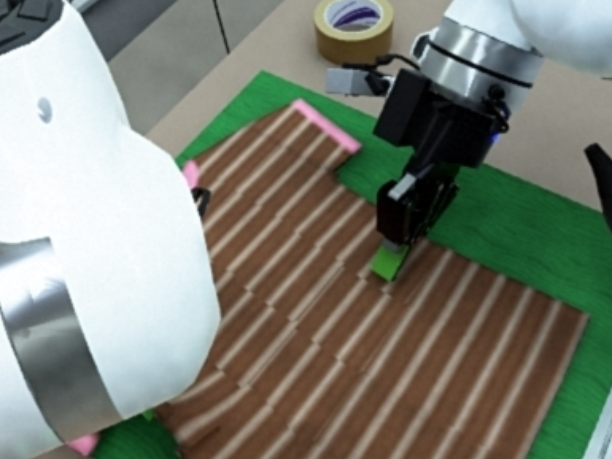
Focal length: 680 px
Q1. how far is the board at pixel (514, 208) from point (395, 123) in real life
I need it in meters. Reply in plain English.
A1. The estimated distance from the board at pixel (514, 208) to point (395, 123) is 0.175 metres.

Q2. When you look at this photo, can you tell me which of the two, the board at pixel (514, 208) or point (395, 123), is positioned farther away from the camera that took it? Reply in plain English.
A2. Between the board at pixel (514, 208) and point (395, 123), the greater distance from the camera belongs to the board at pixel (514, 208).

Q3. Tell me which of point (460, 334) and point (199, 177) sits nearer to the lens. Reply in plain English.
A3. Looking at point (460, 334) and point (199, 177), what sits nearer the lens is point (460, 334).

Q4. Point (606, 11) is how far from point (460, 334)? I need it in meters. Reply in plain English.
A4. The distance from point (460, 334) to point (606, 11) is 0.307 metres.

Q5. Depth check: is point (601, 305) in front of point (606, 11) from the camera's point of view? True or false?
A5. false

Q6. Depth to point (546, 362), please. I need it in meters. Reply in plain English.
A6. In this image, the depth of point (546, 362) is roughly 0.573 metres.

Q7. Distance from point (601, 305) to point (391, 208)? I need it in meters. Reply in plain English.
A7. Point (391, 208) and point (601, 305) are 0.215 metres apart.

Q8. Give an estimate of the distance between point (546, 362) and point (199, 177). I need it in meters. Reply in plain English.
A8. Point (546, 362) and point (199, 177) are 0.377 metres apart.

